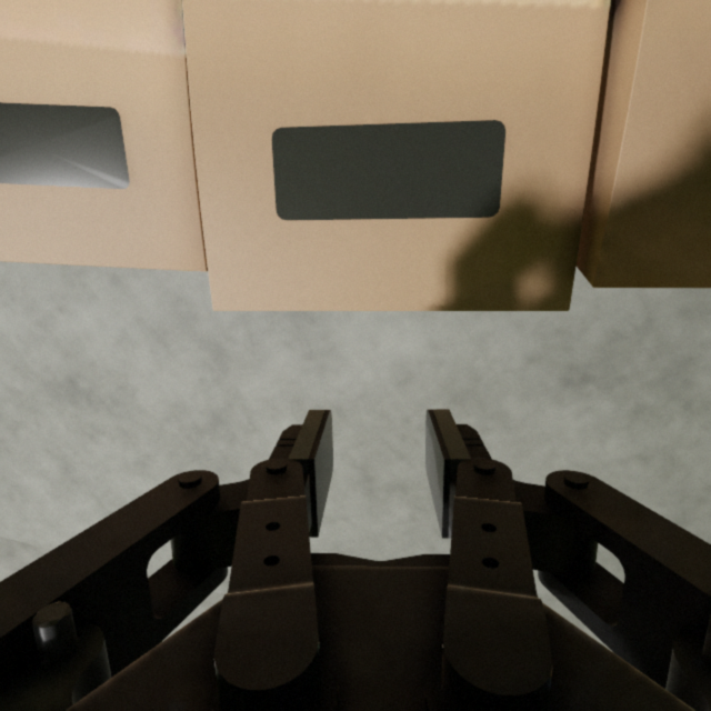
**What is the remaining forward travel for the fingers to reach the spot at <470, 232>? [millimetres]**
44 mm.

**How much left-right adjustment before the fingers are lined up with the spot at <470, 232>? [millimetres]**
Right: 32 mm.

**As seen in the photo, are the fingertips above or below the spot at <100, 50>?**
Below.

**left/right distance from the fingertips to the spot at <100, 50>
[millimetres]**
Left: 108 mm.

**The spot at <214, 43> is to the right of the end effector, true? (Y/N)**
N.

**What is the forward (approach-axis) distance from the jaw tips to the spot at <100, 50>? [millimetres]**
67 mm.

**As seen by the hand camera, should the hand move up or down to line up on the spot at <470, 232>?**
Up.

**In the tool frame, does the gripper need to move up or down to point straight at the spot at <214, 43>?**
Up.

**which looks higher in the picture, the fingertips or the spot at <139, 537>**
The fingertips.

